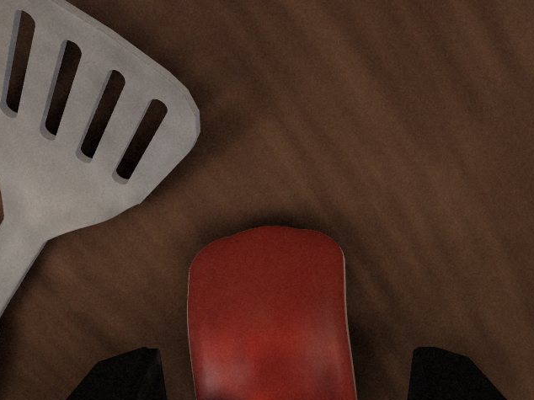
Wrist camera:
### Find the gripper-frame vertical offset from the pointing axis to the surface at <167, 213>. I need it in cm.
Up 3.4 centimeters.

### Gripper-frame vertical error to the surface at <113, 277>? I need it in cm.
Up 1.9 centimeters.

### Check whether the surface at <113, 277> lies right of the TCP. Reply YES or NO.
NO.

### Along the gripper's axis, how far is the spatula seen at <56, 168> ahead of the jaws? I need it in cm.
1.0 centimeters.

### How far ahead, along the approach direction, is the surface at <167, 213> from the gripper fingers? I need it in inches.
0.5 inches.

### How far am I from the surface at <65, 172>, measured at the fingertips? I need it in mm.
61 millimeters.

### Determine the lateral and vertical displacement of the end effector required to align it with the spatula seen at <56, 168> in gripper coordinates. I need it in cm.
Left 4.2 centimeters / up 4.4 centimeters.

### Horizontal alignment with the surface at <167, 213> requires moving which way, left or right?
Left.

